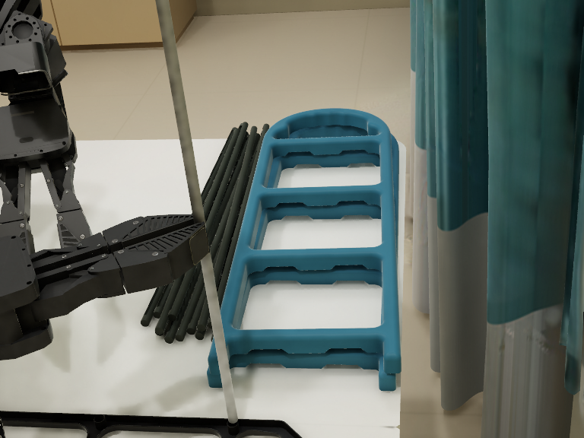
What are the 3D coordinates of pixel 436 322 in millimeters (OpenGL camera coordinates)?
(281, -201, -1605)

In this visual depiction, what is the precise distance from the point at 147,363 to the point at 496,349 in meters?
0.527

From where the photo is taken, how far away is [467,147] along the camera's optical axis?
1.308m

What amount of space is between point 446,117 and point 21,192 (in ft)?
2.261

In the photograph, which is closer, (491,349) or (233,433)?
(233,433)

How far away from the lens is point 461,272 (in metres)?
1.421

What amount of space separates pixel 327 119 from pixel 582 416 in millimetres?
567

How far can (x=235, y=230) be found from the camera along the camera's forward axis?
3.408ft

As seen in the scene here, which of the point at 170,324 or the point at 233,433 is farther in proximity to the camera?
the point at 170,324

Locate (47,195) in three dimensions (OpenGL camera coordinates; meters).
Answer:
(-0.357, 0.034, -1.201)

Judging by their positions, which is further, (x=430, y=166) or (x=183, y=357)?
(x=430, y=166)

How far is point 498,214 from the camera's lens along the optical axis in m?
1.035

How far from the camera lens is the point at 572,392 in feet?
3.634

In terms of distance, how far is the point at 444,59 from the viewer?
1.203 metres

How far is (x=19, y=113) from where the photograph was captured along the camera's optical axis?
2.601 ft

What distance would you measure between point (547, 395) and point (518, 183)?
40.0cm

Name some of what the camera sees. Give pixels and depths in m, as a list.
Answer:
- grey metal rod [195,193]: 0.632 m
- dark grey rod [219,198]: 1.115 m

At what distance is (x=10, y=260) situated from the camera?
599 mm
